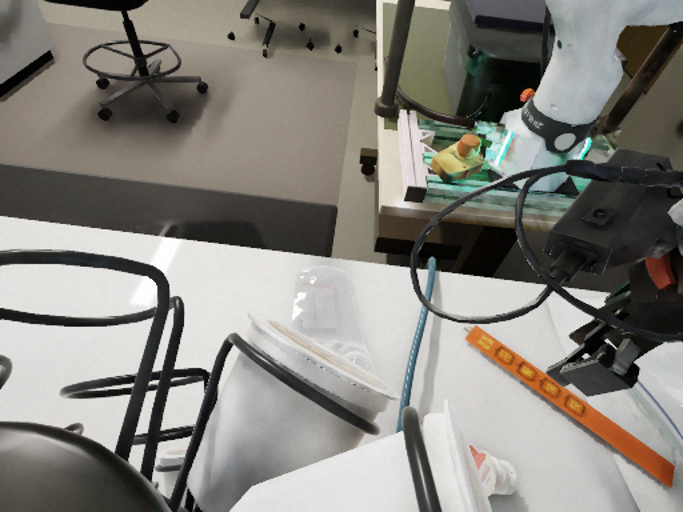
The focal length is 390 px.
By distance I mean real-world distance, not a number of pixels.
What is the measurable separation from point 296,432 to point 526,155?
0.766 metres

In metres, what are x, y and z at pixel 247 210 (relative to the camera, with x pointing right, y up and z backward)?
(-0.426, 0.208, -1.767)

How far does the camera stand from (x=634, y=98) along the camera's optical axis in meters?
0.902

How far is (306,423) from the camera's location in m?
0.093

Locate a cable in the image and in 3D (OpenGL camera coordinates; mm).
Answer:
(412, 355), at (73, -102, -402)

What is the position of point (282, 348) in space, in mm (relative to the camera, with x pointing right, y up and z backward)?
(-15, -23, -96)

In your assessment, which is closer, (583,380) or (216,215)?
(583,380)

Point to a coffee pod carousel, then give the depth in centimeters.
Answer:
(66,471), 5.1 centimeters

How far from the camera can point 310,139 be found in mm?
2192

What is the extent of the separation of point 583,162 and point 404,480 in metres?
0.243

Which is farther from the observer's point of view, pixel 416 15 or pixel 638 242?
pixel 416 15

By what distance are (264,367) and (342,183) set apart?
1918mm

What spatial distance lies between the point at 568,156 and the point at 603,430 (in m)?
0.503

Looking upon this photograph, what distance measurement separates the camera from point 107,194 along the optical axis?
1.752m

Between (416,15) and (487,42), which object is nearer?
(487,42)

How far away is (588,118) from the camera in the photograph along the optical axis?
65.8 centimetres

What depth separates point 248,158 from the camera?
2035mm

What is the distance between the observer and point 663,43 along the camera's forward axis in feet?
2.676

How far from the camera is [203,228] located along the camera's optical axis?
5.481ft
